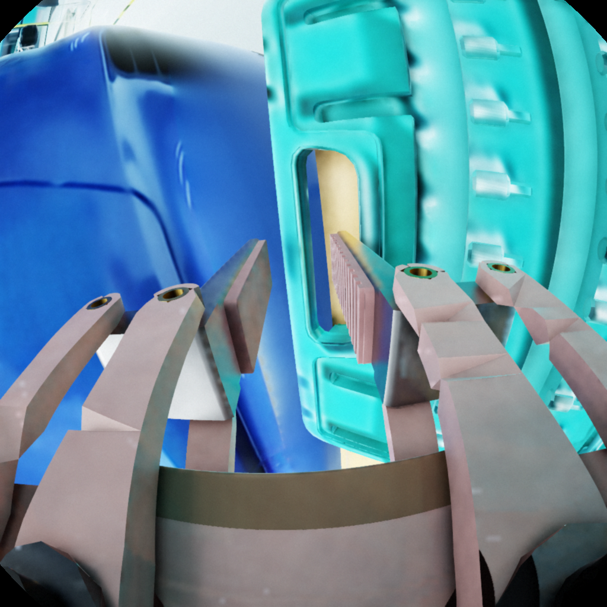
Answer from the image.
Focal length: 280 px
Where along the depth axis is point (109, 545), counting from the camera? 0.9 cm.
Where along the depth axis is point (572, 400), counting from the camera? 7.2 cm.
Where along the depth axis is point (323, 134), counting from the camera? 8.7 cm.
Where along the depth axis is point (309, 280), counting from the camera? 12.5 cm.
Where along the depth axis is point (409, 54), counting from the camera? 6.5 cm.
